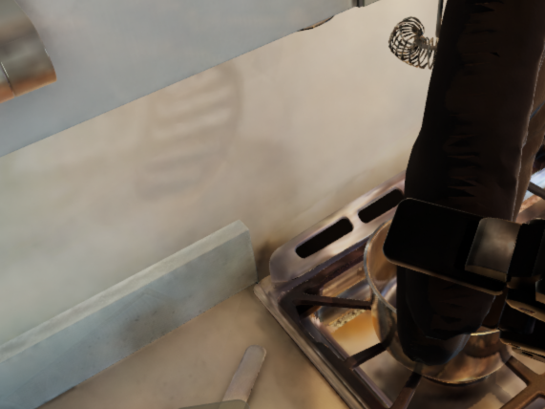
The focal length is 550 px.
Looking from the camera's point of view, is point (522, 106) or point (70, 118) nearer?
point (70, 118)

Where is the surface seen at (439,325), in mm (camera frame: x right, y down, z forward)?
(57, 41, 191)

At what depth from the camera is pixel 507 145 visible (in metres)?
0.20

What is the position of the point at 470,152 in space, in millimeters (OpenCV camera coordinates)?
(69, -18, 196)

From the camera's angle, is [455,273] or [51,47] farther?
[455,273]

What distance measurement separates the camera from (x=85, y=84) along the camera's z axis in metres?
0.16

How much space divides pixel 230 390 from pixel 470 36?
0.54 meters

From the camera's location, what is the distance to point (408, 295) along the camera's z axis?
20.8 centimetres

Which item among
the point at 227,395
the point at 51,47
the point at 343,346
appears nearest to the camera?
the point at 51,47

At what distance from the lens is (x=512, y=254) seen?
15.7 centimetres

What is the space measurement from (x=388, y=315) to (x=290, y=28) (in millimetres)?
409

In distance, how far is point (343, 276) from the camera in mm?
746

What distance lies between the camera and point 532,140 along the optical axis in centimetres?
28.9

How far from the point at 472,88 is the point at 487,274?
6.9 cm

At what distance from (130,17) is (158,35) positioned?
0.01 meters

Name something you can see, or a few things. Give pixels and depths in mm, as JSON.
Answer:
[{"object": "coiled wire utensil", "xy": [420, 40], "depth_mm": 305}]

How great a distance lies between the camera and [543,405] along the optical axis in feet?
2.04

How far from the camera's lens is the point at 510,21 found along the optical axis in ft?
0.64
